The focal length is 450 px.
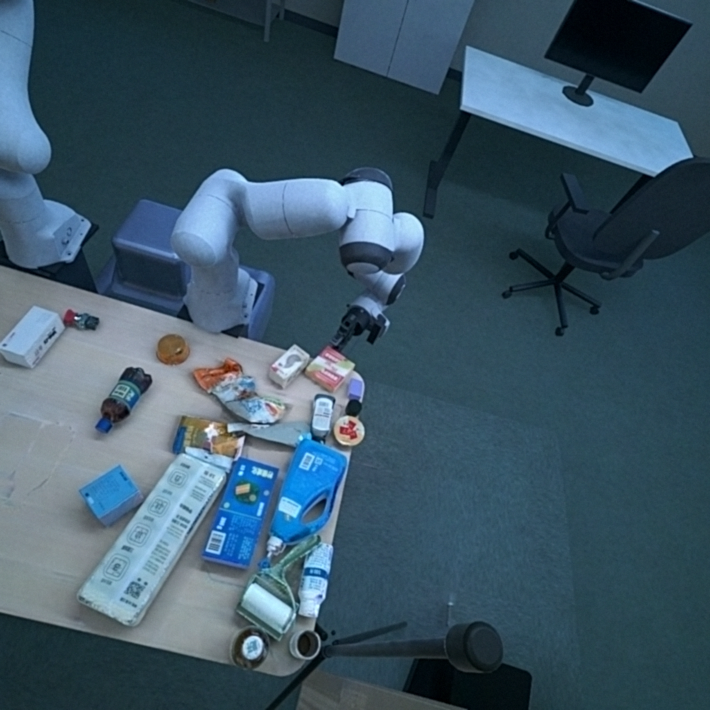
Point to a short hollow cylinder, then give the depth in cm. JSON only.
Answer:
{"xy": [314, 650], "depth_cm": 82.5}

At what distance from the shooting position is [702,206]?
6.151 ft

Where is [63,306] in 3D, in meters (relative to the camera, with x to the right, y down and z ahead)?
(-0.740, -0.122, 1.142)

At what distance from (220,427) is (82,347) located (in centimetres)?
39.8

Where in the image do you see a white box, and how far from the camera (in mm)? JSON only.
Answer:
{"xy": [43, 328], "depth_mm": 1036}

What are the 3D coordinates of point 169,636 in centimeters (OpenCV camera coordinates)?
(-34.6, 52.4, 83.9)

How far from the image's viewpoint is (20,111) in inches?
35.80

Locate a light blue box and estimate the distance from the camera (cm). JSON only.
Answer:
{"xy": [109, 490], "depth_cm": 87.9}

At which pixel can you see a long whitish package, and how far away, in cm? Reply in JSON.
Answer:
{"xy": [148, 559], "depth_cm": 83.4}

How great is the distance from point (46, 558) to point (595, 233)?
229.4 cm

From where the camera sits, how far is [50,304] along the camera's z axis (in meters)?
1.138

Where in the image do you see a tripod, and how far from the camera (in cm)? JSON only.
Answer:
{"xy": [475, 649], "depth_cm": 38.3}

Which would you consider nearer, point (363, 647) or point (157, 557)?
point (363, 647)

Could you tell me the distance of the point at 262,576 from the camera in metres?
0.890

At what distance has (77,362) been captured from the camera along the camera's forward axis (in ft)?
3.523

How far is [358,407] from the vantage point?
3.769ft

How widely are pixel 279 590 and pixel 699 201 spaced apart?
2.137 meters

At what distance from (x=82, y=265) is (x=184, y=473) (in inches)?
30.39

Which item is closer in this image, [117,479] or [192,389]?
[117,479]

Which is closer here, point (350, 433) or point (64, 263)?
point (350, 433)

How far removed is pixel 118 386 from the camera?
1007 millimetres

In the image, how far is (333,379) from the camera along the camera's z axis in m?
1.181
